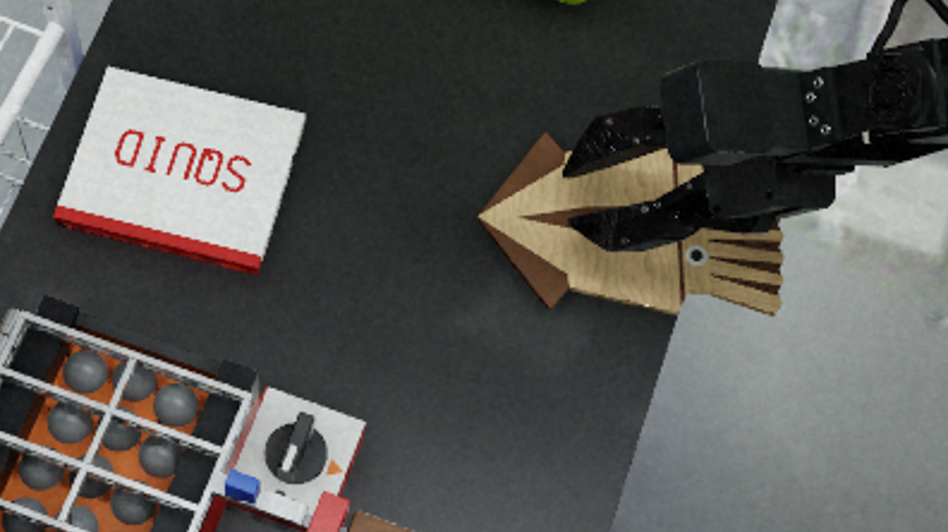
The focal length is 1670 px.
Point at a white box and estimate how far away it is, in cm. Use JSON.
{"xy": [144, 188], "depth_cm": 109.8}
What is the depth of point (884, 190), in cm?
211.1
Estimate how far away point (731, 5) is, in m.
1.158
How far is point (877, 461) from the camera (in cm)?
198.1
